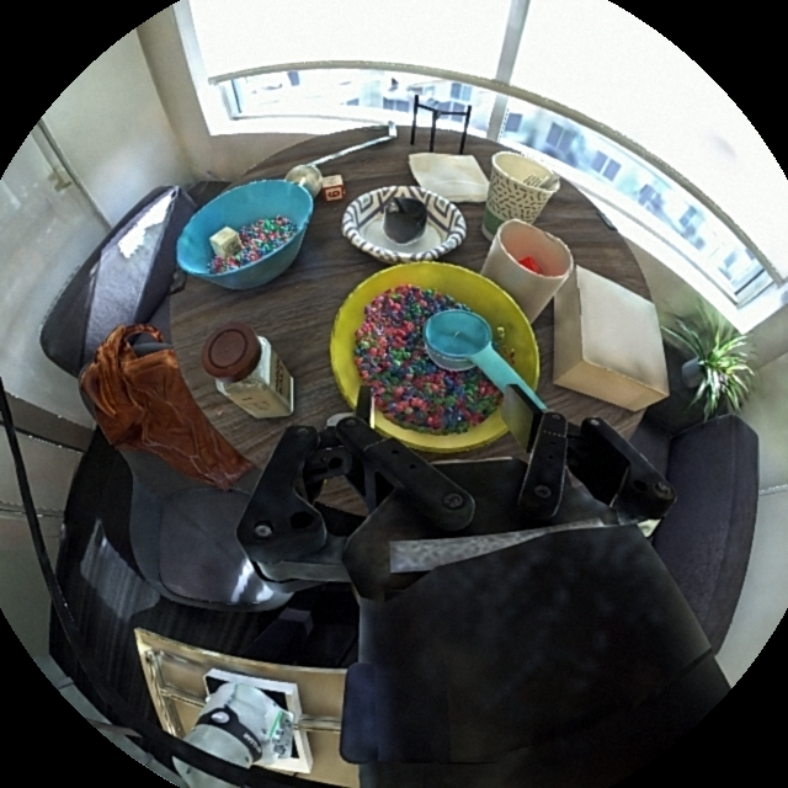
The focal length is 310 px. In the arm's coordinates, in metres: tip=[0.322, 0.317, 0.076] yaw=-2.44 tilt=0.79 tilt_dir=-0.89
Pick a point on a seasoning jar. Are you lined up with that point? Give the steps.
Seasoning jar: at (256, 390)
Going straight down, the gripper lands at: (419, 426)
Error right in the image ~ -0.126 m
Error up in the image ~ 0.019 m
Image right, in the arm's axes = (cos(yaw), sin(yaw)) = (cos(-2.44), sin(-2.44)) = (-0.764, -0.645)
Image up, in the arm's axes = (-sin(yaw), cos(yaw)) = (0.645, -0.764)
Move = error right * image right + error up * image up = -0.126 * (-0.764, -0.645) + 0.019 * (0.645, -0.764) = (0.109, 0.067) m
Target = tip + move = (0.322, 0.317) + (0.109, 0.067) = (0.431, 0.384) m
Length of the move = sqrt(0.109**2 + 0.067**2) = 0.128 m
Lined up (within 0.02 m)? 0.128 >= 0.02, so no
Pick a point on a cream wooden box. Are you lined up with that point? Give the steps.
Cream wooden box: at (622, 371)
Going straight down, the gripper lands at: (419, 426)
Error right in the image ~ 0.207 m
Error up in the image ~ 0.041 m
Image right, in the arm's axes = (cos(yaw), sin(yaw)) = (cos(-2.44), sin(-2.44)) = (-0.764, -0.645)
Image up, in the arm's axes = (-sin(yaw), cos(yaw)) = (0.645, -0.764)
Move = error right * image right + error up * image up = 0.207 * (-0.764, -0.645) + 0.041 * (0.645, -0.764) = (-0.132, -0.165) m
Target = tip + move = (0.322, 0.317) + (-0.132, -0.165) = (0.190, 0.152) m
Length of the move = sqrt((-0.132)**2 + (-0.165)**2) = 0.211 m
Lined up (within 0.02 m)? 0.211 >= 0.02, so no
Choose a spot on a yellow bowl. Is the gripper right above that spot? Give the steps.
Yellow bowl: at (472, 283)
Going straight down, the gripper lands at: (419, 426)
Error right in the image ~ 0.056 m
Error up in the image ~ 0.131 m
Image right, in the arm's axes = (cos(yaw), sin(yaw)) = (cos(-2.44), sin(-2.44)) = (-0.764, -0.645)
Image up, in the arm's axes = (-sin(yaw), cos(yaw)) = (0.645, -0.764)
Move = error right * image right + error up * image up = 0.056 * (-0.764, -0.645) + 0.131 * (0.645, -0.764) = (0.042, -0.136) m
Target = tip + move = (0.322, 0.317) + (0.042, -0.136) = (0.364, 0.181) m
Length of the move = sqrt(0.042**2 + (-0.136)**2) = 0.142 m
Lined up (within 0.02 m)? 0.142 >= 0.02, so no
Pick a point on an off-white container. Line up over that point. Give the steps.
Off-white container: at (520, 286)
Going straight down, the gripper lands at: (419, 426)
Error right in the image ~ 0.093 m
Error up in the image ~ 0.113 m
Image right, in the arm's axes = (cos(yaw), sin(yaw)) = (cos(-2.44), sin(-2.44)) = (-0.764, -0.645)
Image up, in the arm's axes = (-sin(yaw), cos(yaw)) = (0.645, -0.764)
Move = error right * image right + error up * image up = 0.093 * (-0.764, -0.645) + 0.113 * (0.645, -0.764) = (0.002, -0.146) m
Target = tip + move = (0.322, 0.317) + (0.002, -0.146) = (0.324, 0.171) m
Length of the move = sqrt(0.002**2 + (-0.146)**2) = 0.146 m
Lined up already (within 0.02 m)? 0.146 >= 0.02, so no
